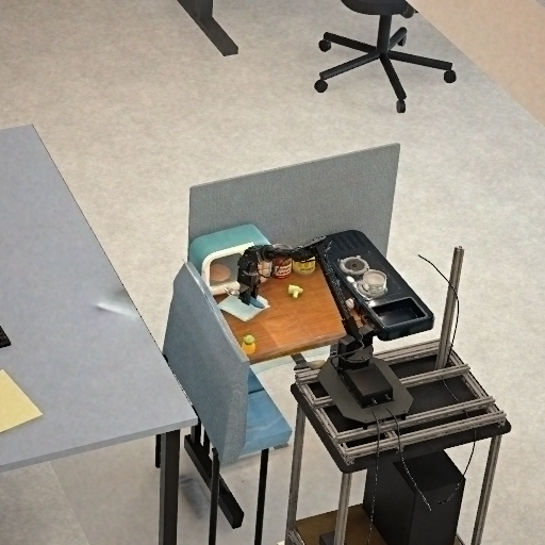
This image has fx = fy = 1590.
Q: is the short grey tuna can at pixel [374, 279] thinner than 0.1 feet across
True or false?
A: false
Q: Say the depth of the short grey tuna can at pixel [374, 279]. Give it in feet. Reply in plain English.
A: Close to 14.9 feet.
